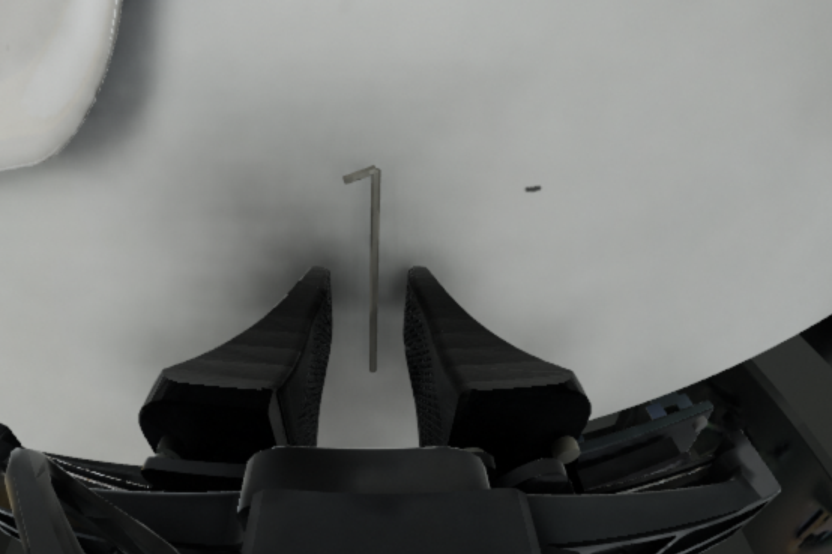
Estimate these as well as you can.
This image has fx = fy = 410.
How far are the gripper fingertips from the surface at (664, 162) (centimeters)? Return JSON.
Answer: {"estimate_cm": 10.8}
How far are the gripper fingertips from the surface at (491, 125) (centimeters)? Return JSON.
Answer: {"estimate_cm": 6.1}
How far are the gripper fingertips from the surface at (589, 42) (centimeters)? Return JSON.
Answer: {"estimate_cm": 10.0}
